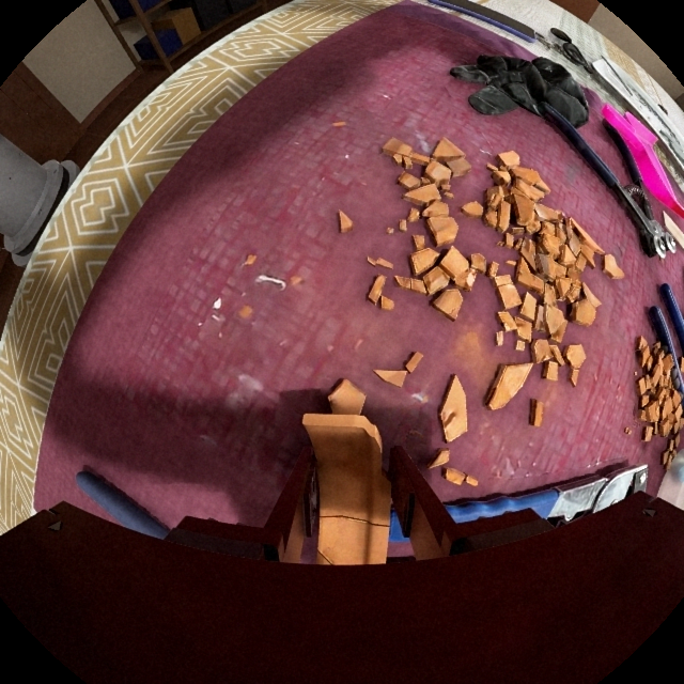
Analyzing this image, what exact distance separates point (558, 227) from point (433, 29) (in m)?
0.28

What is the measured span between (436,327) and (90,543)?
16.1 centimetres

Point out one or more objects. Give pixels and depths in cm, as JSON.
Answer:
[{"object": "black rubber glove", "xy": [511, 80], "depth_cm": 16.4}, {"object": "shard", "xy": [509, 377], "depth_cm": 14.0}, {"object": "blue-handled wheeled nippers", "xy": [650, 229], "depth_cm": 14.5}]

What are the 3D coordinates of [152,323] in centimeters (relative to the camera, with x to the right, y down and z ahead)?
(-11.3, -1.1, 14.9)

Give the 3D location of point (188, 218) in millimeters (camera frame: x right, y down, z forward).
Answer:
(-96, -78, 156)

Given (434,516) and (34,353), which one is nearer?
(434,516)

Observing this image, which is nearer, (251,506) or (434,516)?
(434,516)

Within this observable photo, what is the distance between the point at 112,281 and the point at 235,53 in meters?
0.26

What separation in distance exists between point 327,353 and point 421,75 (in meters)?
0.25

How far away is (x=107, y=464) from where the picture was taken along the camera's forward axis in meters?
0.14

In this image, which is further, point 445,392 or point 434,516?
point 445,392

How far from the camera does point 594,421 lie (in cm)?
14.2

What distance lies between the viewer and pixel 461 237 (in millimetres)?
154

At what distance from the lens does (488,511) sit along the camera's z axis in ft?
0.41

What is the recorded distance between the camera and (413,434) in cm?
14.3

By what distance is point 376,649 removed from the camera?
0.02 meters

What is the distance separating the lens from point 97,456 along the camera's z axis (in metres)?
0.14

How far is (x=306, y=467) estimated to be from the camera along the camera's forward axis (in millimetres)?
110
